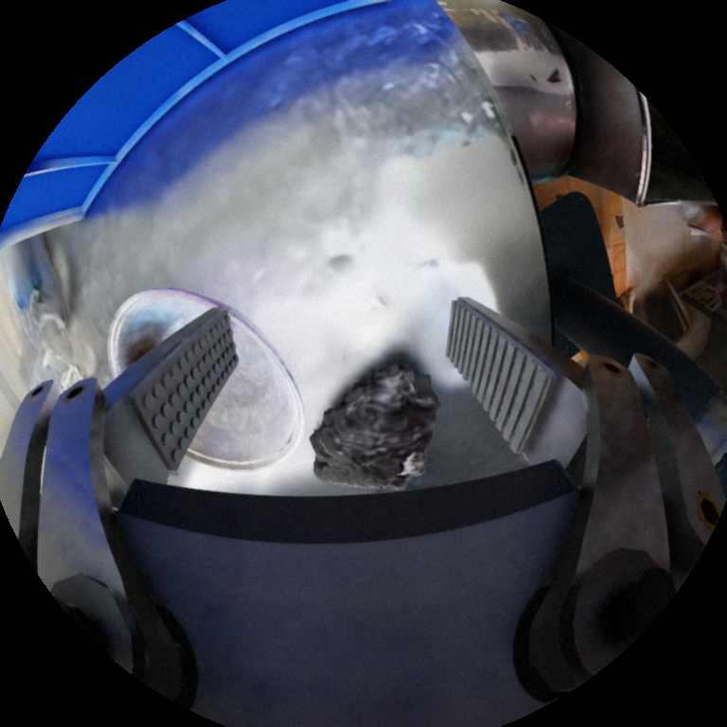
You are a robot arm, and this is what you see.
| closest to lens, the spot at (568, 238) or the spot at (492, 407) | The spot at (492, 407). |
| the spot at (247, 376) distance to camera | 22.4 cm. |
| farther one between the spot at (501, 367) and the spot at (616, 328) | The spot at (616, 328). |
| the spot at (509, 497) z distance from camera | 2.1 cm. |
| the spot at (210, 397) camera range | 6.9 cm. |
